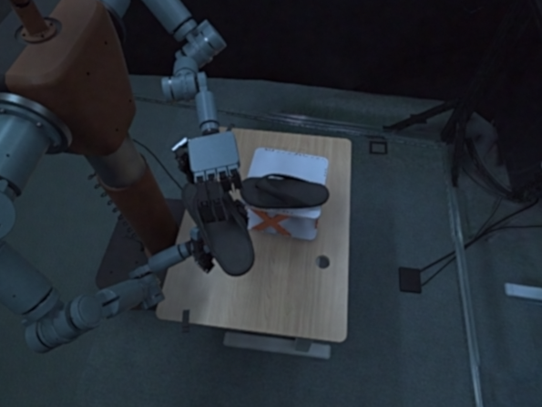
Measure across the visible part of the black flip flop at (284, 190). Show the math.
Actual size ~ 11.4 cm
Edge pixels: (284, 174), (284, 208)
Size in the image = 208 - 174 = 34 px
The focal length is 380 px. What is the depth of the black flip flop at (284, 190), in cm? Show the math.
Distance = focal length * actual size / size in the image = 380 * 11.4 / 34 = 127.4 cm
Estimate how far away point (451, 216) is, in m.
2.024
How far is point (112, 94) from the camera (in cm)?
89.8
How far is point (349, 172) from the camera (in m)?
1.495
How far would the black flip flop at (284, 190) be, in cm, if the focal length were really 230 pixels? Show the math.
Distance = focal length * actual size / size in the image = 230 * 11.4 / 34 = 77.1 cm
